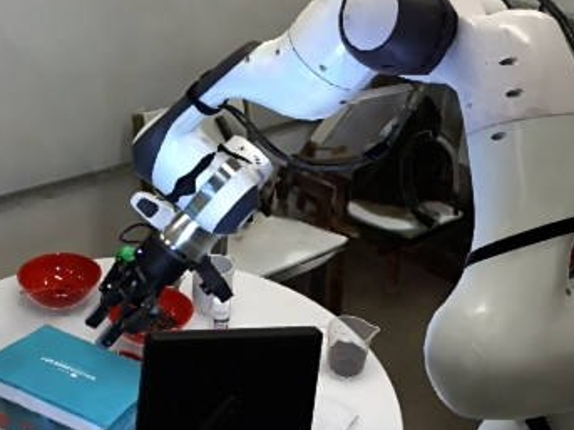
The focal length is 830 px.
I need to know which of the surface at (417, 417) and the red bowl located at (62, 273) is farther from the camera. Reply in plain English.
It's the surface at (417, 417).
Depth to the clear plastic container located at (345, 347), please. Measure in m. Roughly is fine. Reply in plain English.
The camera is 1.5 meters from the clear plastic container located at (345, 347).
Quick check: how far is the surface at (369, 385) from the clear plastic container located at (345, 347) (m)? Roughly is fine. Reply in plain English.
Approximately 0.1 meters.
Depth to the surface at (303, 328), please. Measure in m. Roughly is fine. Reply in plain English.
0.6 meters, roughly.
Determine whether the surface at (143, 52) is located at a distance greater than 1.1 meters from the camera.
yes
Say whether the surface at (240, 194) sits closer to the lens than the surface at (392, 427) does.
yes
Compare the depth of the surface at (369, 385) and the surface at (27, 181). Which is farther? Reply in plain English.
The surface at (27, 181) is the farther one.
